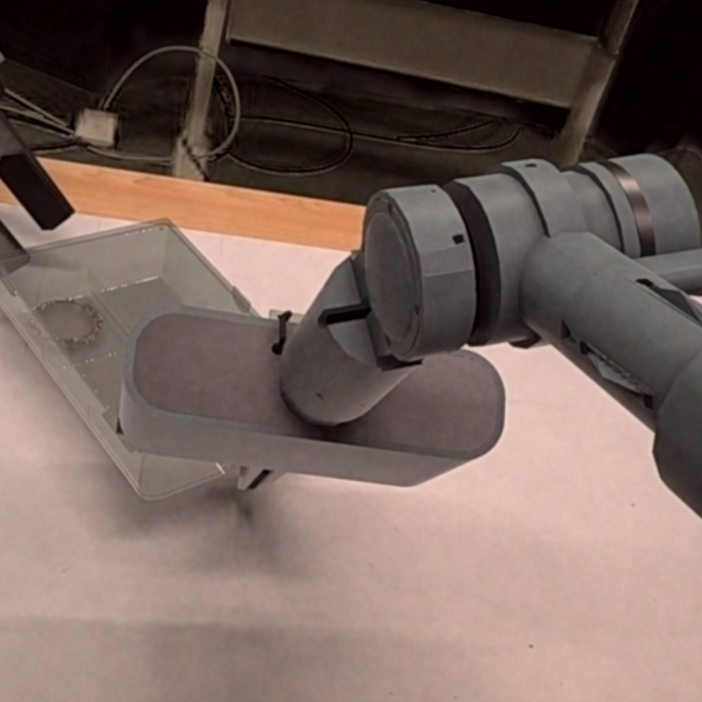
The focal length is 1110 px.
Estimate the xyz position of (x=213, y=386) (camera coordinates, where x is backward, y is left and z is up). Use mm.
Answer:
(-442, 55, -14)

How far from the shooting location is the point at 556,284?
29.7cm

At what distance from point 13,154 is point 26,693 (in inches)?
14.50

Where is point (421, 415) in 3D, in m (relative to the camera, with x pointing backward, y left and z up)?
(-0.459, -0.029, -0.027)

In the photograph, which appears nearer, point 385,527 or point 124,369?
point 124,369

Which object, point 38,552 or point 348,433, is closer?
point 348,433

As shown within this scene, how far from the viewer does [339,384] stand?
380mm

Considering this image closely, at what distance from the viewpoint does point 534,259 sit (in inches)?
12.19

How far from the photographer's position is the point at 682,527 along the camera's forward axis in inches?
27.18

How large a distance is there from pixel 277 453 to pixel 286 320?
5.9cm

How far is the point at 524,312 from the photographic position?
314 mm

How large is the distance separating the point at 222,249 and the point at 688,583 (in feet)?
1.298

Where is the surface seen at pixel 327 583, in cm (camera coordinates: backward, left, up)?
(-59.8, 1.3, -12.5)

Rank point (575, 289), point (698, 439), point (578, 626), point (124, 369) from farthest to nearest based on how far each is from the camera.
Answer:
1. point (578, 626)
2. point (124, 369)
3. point (575, 289)
4. point (698, 439)

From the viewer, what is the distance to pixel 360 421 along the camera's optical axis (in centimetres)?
45.2

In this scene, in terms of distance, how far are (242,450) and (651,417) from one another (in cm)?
25.0

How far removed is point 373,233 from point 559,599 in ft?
1.190

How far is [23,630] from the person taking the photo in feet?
1.759

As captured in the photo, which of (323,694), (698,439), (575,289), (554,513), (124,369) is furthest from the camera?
(554,513)

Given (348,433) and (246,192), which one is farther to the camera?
(246,192)

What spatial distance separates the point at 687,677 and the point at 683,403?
0.416 meters

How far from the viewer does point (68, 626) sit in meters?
0.543

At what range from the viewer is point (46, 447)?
2.062ft
